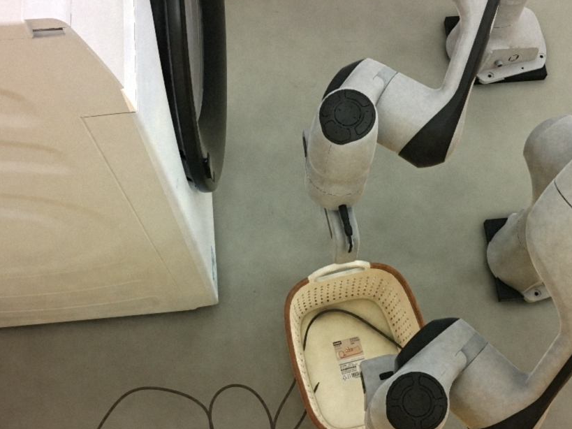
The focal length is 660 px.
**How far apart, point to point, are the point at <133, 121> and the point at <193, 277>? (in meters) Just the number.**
0.493

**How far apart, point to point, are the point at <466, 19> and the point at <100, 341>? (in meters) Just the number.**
0.875

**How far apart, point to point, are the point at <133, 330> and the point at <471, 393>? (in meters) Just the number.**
0.730

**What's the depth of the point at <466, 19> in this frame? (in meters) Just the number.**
0.830

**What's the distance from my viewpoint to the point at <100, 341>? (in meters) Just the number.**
1.269

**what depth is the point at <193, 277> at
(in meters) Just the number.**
1.100

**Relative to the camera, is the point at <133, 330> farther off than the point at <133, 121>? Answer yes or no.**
yes

